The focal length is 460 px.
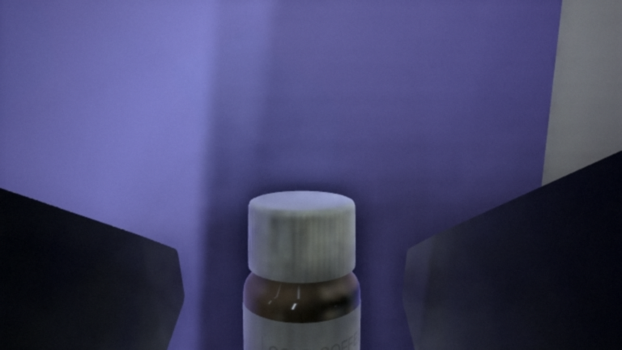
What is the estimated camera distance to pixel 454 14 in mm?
99

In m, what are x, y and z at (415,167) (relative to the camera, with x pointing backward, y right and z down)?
(-0.103, 0.023, -0.002)

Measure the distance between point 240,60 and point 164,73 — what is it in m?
0.02

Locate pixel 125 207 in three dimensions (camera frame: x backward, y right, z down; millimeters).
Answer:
(-103, -41, 7)

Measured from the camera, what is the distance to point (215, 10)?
0.320 ft

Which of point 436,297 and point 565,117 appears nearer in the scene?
point 436,297

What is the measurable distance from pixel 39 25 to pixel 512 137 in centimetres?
10.4

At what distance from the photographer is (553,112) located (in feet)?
0.34

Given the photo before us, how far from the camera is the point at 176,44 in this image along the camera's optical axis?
9.8cm

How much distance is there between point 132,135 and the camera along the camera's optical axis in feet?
0.33

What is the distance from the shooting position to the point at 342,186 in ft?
0.34

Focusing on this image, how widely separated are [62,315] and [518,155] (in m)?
0.09

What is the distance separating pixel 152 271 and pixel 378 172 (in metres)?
0.05

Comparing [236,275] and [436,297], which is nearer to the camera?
[436,297]

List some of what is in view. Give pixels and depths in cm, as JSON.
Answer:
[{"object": "small bottle", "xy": [300, 301], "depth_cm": 8.3}]

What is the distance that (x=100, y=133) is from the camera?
0.10m

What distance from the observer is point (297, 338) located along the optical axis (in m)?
0.08
